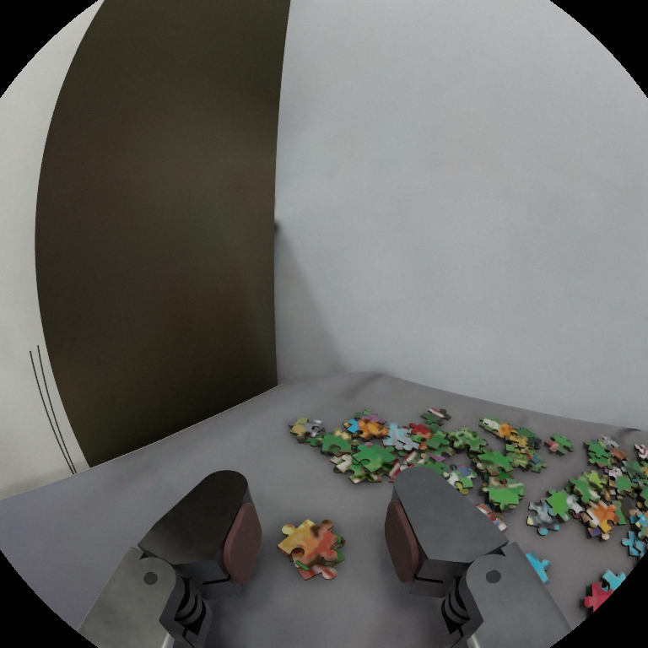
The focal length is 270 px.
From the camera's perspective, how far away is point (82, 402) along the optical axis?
0.232 metres

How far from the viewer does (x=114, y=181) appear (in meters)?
0.226

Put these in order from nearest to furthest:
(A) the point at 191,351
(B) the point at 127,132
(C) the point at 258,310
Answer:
(B) the point at 127,132
(A) the point at 191,351
(C) the point at 258,310

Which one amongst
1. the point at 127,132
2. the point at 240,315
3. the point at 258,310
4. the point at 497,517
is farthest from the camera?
the point at 258,310

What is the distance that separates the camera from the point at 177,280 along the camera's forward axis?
32.9 cm

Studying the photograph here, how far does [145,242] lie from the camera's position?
281mm

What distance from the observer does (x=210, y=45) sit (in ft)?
0.804

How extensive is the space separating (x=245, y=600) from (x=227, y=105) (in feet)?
1.807

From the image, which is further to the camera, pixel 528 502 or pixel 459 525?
pixel 528 502

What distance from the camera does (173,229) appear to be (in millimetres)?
309

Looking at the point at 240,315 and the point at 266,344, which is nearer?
the point at 240,315

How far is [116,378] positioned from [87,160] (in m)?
0.272

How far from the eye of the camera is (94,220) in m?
0.219

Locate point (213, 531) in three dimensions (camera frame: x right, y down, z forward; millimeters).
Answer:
(-38, 71, 69)

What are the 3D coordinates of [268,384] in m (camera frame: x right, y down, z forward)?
(-0.106, 0.115, 0.504)

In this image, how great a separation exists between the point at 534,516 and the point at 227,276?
45.6 centimetres

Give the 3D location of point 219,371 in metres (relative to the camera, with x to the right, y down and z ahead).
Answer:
(-0.167, 0.076, 0.409)

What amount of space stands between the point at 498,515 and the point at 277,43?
76.0 cm

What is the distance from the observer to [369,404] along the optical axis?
29.3cm

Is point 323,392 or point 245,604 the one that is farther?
point 323,392

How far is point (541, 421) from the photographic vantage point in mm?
225

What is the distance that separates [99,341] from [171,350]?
4.16 inches

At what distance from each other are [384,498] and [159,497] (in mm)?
162
